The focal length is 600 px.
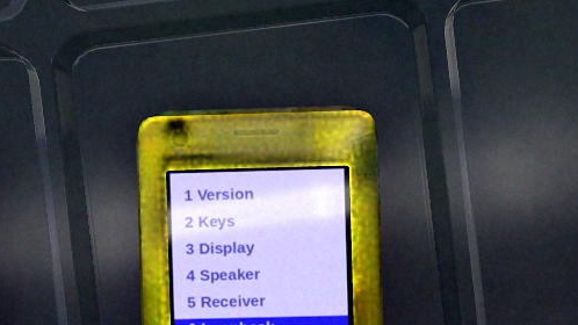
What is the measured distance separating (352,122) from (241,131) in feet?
0.081

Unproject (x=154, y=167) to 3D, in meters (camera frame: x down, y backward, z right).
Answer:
(0.001, -0.133, -0.030)

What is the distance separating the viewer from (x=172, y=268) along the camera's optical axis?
0.133m

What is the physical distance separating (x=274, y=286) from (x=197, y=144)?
0.036m

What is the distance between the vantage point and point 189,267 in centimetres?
13.3

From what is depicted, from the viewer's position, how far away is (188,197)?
0.133 meters

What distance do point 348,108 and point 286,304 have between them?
46mm

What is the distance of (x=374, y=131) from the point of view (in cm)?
13.5

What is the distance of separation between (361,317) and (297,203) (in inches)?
1.14

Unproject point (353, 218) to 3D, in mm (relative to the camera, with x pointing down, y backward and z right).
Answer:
(13, -135, 14)

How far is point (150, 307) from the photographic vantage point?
0.133 metres

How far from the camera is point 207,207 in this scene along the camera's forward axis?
0.134m

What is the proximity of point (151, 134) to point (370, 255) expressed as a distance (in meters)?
0.056

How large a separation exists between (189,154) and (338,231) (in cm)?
3.7

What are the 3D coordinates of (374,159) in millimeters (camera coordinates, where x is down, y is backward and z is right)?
(-1, -135, 19)

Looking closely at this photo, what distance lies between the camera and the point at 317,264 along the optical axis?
0.442ft

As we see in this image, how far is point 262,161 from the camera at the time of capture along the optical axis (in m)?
0.134

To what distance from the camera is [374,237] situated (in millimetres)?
135
